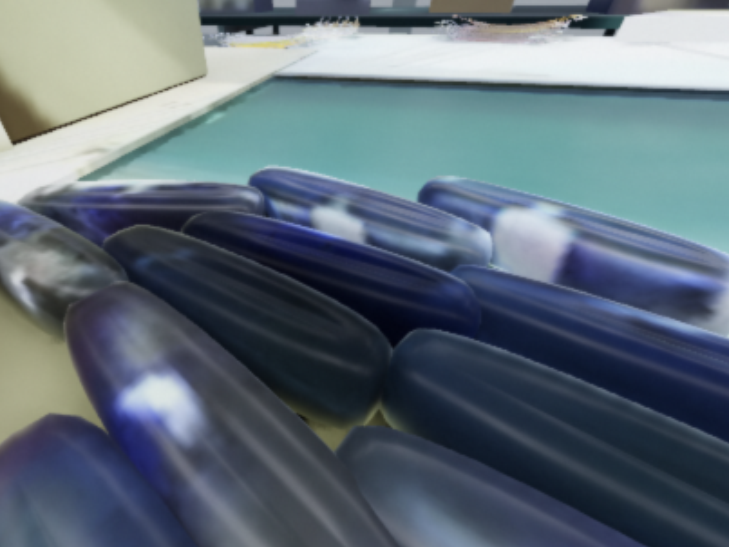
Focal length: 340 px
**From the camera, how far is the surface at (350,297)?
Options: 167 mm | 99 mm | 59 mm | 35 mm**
99 mm

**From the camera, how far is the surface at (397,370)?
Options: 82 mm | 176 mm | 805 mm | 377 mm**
82 mm

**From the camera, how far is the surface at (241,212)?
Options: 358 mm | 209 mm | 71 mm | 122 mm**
122 mm

